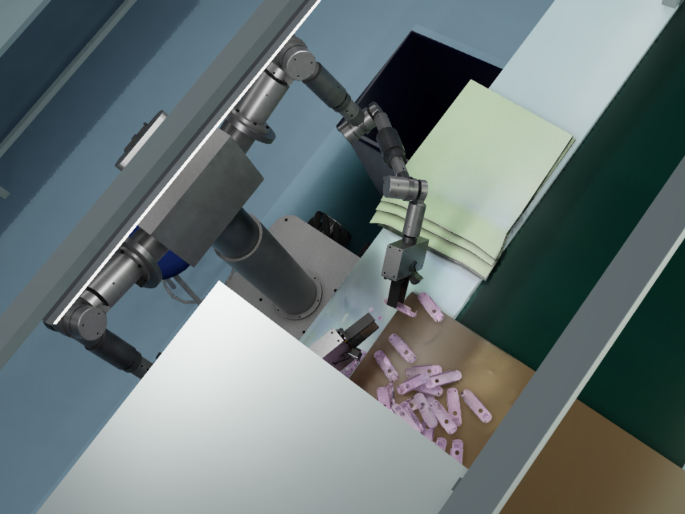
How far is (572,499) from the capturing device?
150.9 cm

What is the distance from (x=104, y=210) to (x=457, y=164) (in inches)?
47.06

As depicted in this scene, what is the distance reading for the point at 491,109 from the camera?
75.63 inches

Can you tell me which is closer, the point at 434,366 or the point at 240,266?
the point at 434,366

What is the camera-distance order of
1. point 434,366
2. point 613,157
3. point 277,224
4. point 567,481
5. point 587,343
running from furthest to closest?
point 277,224
point 613,157
point 434,366
point 567,481
point 587,343

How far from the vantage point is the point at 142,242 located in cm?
154.6

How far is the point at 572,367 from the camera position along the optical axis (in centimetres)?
67.9

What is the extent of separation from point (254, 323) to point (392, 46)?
2219 mm

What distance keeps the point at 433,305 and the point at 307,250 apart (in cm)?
79.3

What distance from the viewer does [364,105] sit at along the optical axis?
2.285 m

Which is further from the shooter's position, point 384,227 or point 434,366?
point 384,227

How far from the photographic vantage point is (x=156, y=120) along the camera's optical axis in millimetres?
1345

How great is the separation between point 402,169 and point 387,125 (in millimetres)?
196

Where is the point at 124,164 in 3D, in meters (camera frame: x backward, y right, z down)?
(-1.331, -0.450, -0.191)

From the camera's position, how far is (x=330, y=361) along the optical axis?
1.580 meters

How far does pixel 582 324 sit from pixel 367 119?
1.232 metres

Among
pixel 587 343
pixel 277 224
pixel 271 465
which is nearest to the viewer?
pixel 587 343

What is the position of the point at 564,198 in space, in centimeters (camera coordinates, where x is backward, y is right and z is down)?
(-179.8, 60.6, -15.9)

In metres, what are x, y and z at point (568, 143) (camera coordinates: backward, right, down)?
(-1.823, 0.623, -0.314)

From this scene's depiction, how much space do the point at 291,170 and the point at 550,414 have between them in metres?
2.377

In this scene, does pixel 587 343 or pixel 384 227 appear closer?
pixel 587 343

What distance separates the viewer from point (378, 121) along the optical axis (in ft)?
5.828

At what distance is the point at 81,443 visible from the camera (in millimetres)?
2707
